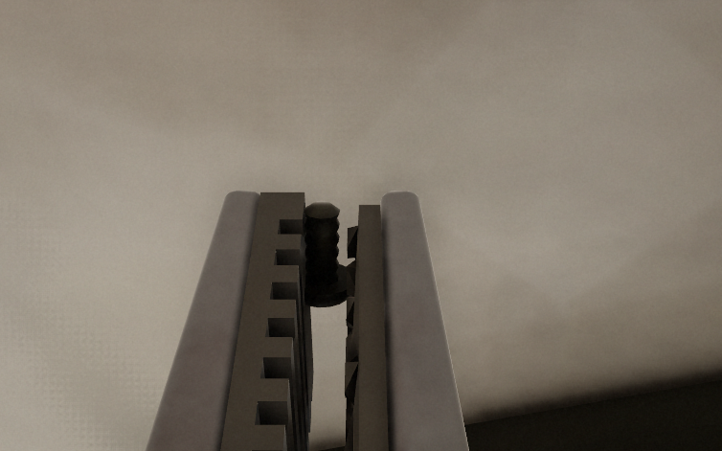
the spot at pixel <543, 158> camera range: 10 cm.
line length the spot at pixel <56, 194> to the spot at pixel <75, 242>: 1 cm.
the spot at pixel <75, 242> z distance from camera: 13 cm.
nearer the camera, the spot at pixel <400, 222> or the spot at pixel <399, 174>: The spot at pixel <400, 222>.
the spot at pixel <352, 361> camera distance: 7 cm.
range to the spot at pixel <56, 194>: 12 cm.
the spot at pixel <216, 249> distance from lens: 7 cm.
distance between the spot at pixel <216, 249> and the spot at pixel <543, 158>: 5 cm.
